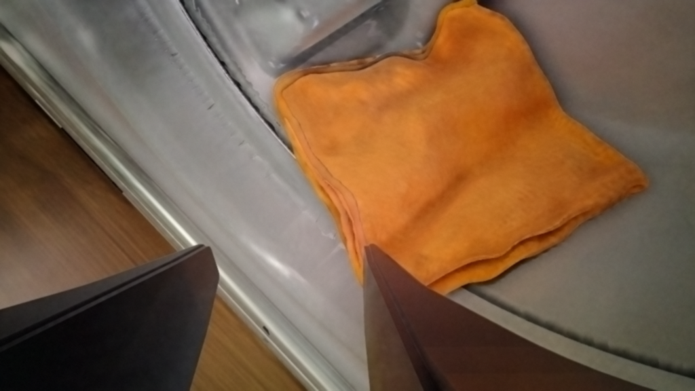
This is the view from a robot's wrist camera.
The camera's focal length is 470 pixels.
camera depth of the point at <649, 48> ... 0.15 m
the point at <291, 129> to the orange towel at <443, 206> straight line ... 0.06 m
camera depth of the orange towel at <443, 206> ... 0.16 m
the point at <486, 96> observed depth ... 0.16 m
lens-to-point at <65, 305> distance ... 0.06 m
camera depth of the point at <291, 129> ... 0.16 m
